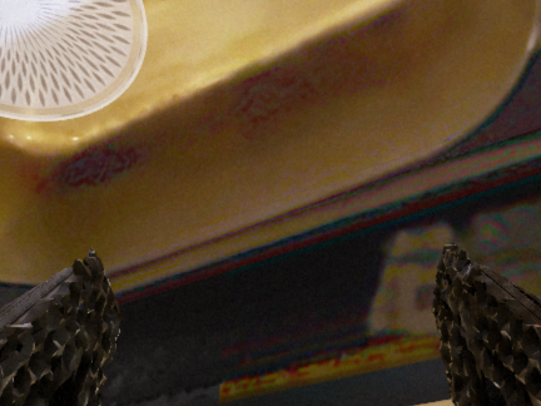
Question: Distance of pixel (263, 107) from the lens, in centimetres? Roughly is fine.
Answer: around 53 centimetres

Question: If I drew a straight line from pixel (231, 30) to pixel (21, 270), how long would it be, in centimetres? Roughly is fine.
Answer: around 30 centimetres

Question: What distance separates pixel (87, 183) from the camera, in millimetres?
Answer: around 612 millimetres

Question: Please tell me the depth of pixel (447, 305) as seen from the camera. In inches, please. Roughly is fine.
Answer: around 4 inches

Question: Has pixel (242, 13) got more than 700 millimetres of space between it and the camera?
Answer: no

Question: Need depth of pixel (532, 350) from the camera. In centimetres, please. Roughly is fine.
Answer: around 7 centimetres

